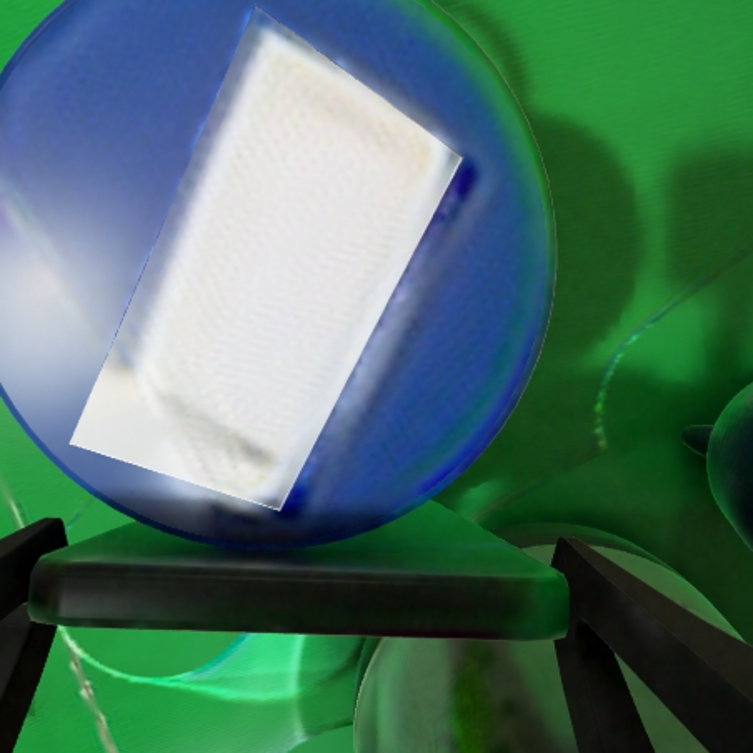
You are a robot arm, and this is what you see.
To point my fingers straight at the surface at (673, 154), up or down in my image?
up
Robot: what's my move to the surface at (229, 10) in my own frame, on all axes in centimetres? Number only. Count right and up and forward as positive.
-0.9, 8.6, 1.2
Could you tell me how far to the left or right the surface at (673, 154) is from the fingers in centimetres? Number only. Count right as positive.
12.8
Relative to the hand, does the surface at (493, 85) fall on the left or right?
right
